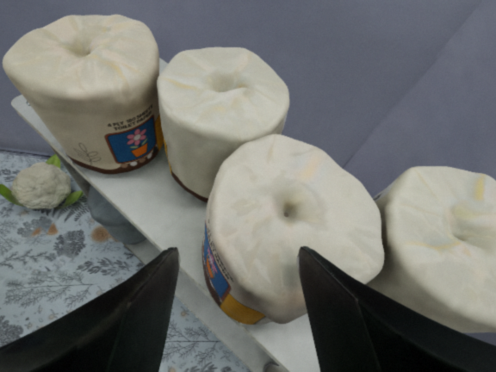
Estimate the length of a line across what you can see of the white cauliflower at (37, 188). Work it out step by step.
Real size ≈ 10.2 cm
Opposite edges: (26, 167), (49, 209)
Apparent size = √((49 − 26)² + (209 − 167)²) = 48 px
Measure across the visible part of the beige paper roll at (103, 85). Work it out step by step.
Real size ≈ 12.1 cm
Opposite edges: (47, 128), (157, 45)
Apparent size = √((157 − 47)² + (128 − 45)²) = 138 px
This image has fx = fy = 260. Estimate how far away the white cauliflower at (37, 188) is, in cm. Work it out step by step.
Distance = focal length × real size ÷ apparent size = 260 × 10.2 ÷ 48 = 55.2 cm
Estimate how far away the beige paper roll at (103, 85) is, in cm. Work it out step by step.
Distance = focal length × real size ÷ apparent size = 260 × 12.1 ÷ 138 = 22.8 cm
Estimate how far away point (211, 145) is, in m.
0.20
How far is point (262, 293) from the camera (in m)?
0.14
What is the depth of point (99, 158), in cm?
25.7
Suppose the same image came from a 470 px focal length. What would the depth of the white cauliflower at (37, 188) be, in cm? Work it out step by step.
Distance = focal length × real size ÷ apparent size = 470 × 10.2 ÷ 48 = 99.9 cm
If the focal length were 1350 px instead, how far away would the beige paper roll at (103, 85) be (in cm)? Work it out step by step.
Distance = focal length × real size ÷ apparent size = 1350 × 12.1 ÷ 138 = 118.4 cm
